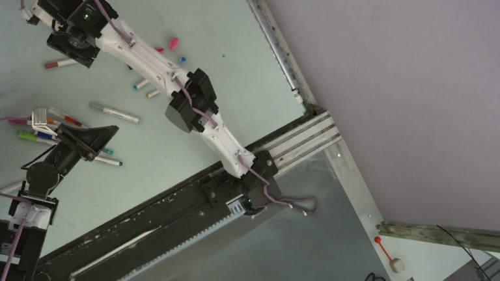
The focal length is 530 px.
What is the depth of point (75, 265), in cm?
124.6
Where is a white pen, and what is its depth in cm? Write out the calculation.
Pixel: (129, 117)
Opposite edges: (103, 108), (140, 121)
Size in pixels = sqrt((140 - 103)^2 + (121 - 108)^2) = 39 px
Physical size ≈ 9.3 cm
Distance = focal length * physical size / size in pixels = 530 * 9.3 / 39 = 126.4 cm
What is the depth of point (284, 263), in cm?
139.1
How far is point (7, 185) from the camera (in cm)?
122.2
